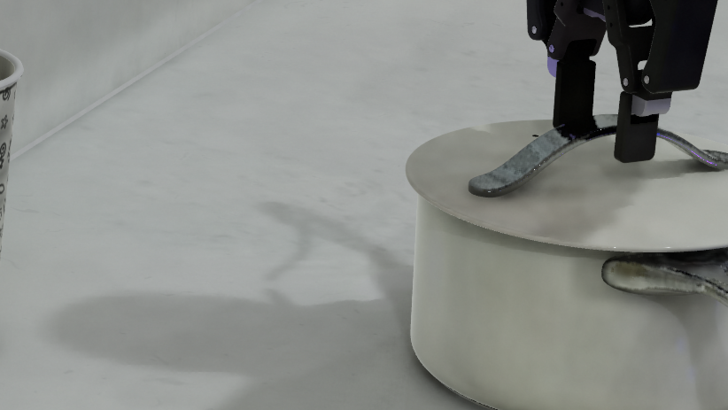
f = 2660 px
The spot at (661,335) is how far from the pot lid @ (467,169)? Report lengths in feet.
=> 0.5 feet
Please determine whether the spot at (153,103) is closer to the camera than the pot lid @ (467,169).
=> No
Roughly how far is the spot at (37,297) from the spot at (561,158) in the actual scene? Report lengths in feet.
=> 1.0 feet
please estimate depth for the spot at (561,158)
Report lengths in feet.
=> 4.7 feet
